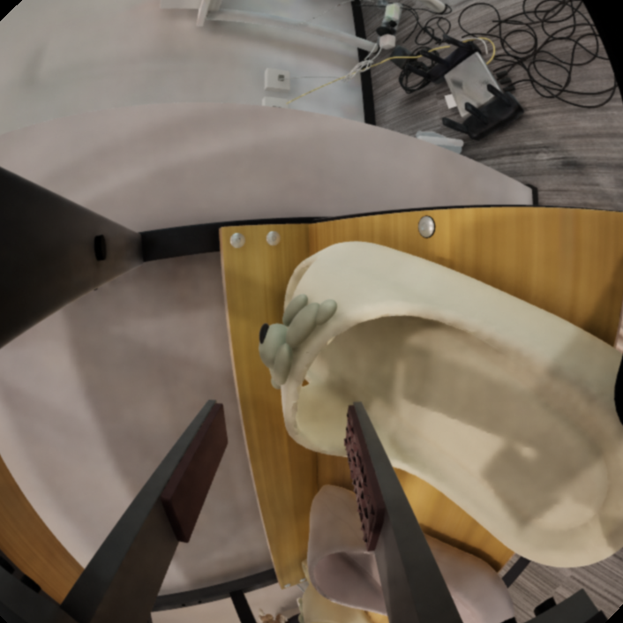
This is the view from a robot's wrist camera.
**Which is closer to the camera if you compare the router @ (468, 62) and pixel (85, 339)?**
pixel (85, 339)

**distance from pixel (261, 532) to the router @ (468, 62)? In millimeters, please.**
1238

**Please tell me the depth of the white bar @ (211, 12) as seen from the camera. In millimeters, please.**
595

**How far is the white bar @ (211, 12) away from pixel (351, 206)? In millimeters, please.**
1024

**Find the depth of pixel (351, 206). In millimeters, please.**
329

